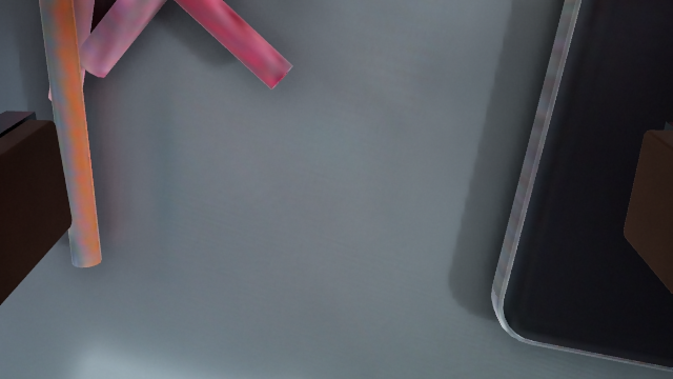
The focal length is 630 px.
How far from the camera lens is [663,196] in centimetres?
7.4

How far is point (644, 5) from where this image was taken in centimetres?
16.2

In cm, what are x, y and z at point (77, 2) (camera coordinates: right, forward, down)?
(-7.2, 17.6, -5.2)

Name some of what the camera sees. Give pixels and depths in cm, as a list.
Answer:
- red paper decoration (235, 36): 16.1 cm

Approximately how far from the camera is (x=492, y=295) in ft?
0.63

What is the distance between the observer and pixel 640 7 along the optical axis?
162mm

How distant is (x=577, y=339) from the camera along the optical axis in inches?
7.32

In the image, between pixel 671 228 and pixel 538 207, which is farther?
pixel 538 207

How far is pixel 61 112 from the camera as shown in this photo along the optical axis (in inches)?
6.97

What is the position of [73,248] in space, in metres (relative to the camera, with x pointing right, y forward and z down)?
(-0.079, 0.190, 0.018)

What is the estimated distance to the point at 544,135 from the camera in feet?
0.56

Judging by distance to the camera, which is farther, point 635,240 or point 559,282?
point 559,282

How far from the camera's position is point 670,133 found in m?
0.08

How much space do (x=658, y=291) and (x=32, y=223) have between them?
0.17 metres

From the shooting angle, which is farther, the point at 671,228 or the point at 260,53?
the point at 260,53

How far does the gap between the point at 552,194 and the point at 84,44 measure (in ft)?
0.45

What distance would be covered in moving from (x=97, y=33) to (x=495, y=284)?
0.446 ft
